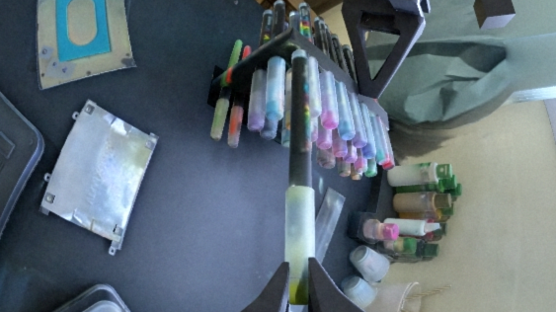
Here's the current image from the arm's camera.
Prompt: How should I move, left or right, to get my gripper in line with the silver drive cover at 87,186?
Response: left

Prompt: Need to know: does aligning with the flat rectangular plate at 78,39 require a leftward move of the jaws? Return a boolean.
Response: true

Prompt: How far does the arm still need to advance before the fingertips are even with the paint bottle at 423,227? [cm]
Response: 24 cm

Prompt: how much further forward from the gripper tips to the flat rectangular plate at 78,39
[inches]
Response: 4 in

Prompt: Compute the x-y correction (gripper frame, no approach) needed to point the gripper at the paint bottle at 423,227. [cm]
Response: 19 cm to the right / 15 cm down

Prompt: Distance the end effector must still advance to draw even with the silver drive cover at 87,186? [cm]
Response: 6 cm

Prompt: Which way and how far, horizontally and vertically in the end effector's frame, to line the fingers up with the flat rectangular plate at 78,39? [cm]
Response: 19 cm to the left / 12 cm up

